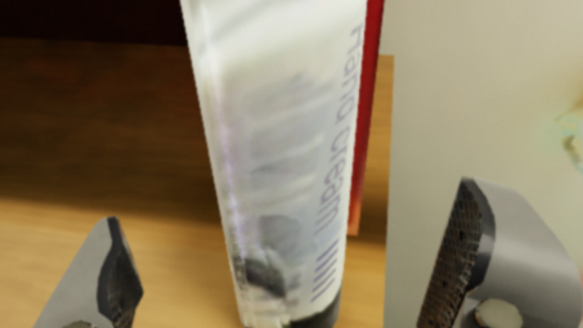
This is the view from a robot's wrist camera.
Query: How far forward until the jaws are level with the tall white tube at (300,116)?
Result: ~0.010 m.
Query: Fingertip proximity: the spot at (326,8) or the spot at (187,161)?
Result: The spot at (326,8).
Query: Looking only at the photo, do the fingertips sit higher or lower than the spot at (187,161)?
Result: Lower.
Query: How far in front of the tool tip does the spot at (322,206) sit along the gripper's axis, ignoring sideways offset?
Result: ~0.012 m.
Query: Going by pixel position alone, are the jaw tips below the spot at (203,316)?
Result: No.
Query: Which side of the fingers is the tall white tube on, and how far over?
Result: Right: 0.005 m.
